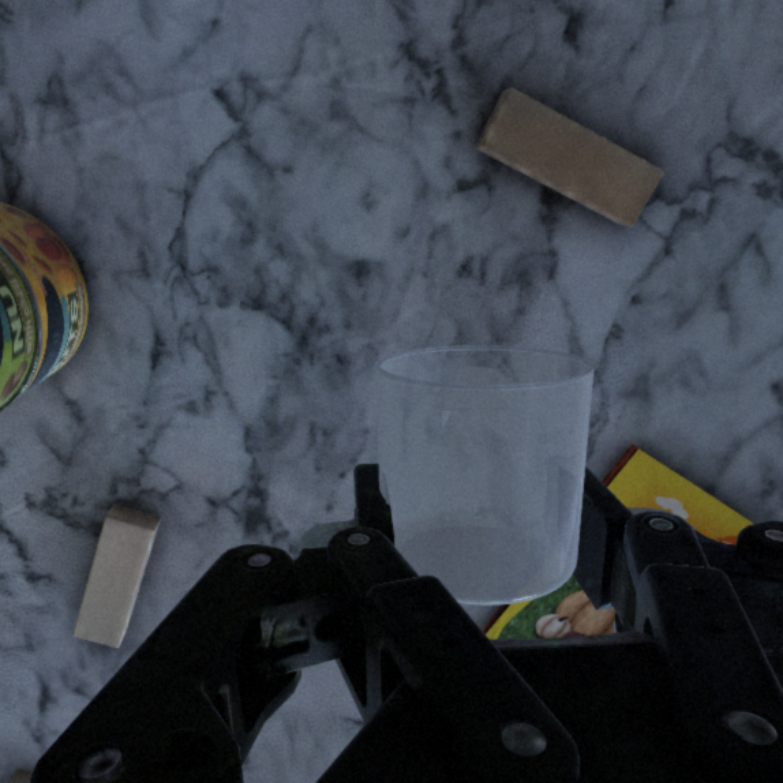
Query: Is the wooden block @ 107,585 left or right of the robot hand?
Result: left
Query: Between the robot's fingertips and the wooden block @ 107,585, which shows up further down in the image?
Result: the wooden block @ 107,585
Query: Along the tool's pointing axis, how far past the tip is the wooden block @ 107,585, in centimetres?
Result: approx. 14.6 centimetres
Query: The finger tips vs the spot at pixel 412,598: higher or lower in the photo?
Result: higher
